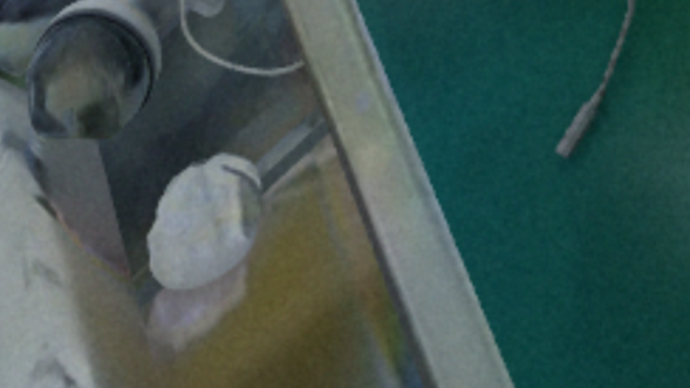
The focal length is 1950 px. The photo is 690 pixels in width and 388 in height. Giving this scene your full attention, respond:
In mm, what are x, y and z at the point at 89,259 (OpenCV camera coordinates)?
(-172, 44, 1305)

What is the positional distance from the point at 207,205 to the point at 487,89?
1.056 ft

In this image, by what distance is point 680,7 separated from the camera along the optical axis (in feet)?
3.047

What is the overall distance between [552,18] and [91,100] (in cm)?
40.3

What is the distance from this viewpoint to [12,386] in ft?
4.019

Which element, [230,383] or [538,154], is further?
[230,383]

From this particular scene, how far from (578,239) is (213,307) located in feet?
1.310

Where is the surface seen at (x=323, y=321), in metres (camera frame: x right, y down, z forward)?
(-0.013, 0.078, 1.189)

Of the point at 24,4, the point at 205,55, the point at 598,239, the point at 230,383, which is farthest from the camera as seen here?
the point at 24,4

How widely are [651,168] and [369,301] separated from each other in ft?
0.983

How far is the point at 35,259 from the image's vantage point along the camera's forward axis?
1258 mm

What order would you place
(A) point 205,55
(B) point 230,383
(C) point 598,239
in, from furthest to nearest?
(A) point 205,55 > (B) point 230,383 > (C) point 598,239

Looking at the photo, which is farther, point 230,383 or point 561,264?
point 230,383

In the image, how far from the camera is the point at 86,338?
124.3 centimetres

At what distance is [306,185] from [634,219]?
1.233 ft

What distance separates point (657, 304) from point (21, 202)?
21.52 inches

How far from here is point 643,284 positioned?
2.907 ft

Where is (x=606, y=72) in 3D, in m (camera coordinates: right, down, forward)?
(0.124, -0.058, 0.938)

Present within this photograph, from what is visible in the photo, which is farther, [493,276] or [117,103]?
[117,103]

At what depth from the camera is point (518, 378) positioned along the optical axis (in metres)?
0.918

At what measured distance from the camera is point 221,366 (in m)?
1.240

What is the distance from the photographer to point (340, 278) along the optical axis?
46.91 inches

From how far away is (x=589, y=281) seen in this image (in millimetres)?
908
